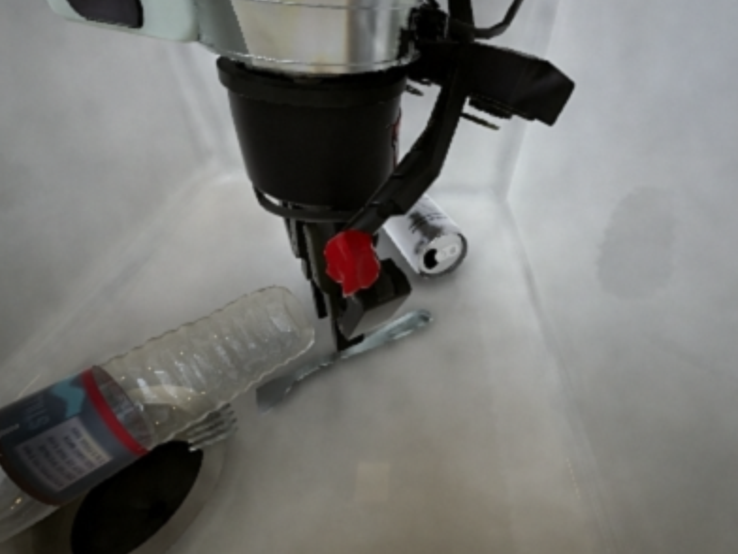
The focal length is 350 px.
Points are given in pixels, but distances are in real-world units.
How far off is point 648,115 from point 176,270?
381mm

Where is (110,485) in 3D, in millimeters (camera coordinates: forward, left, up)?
(281, 173, -144)

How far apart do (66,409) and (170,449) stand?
0.120 metres

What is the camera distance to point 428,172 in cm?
12.3

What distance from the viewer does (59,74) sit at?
11.44 inches

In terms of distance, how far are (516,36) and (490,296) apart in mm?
269

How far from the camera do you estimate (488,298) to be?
310 millimetres

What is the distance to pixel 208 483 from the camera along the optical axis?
223 millimetres

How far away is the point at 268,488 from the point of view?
213mm

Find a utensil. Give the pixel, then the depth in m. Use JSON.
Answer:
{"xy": [407, 323], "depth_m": 0.291}

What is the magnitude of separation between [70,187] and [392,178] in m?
0.284

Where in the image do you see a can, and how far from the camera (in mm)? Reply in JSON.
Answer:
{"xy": [424, 232], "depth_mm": 300}

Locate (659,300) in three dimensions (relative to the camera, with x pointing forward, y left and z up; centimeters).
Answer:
(15.1, -14.4, -1.1)

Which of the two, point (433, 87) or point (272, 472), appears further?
point (433, 87)

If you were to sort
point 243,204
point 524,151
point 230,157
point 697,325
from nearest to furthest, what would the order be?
point 697,325 < point 524,151 < point 243,204 < point 230,157

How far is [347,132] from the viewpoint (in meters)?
0.137

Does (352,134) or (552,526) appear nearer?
(352,134)

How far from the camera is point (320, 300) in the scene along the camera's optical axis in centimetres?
26.4

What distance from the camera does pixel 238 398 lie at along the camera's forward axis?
25.8cm
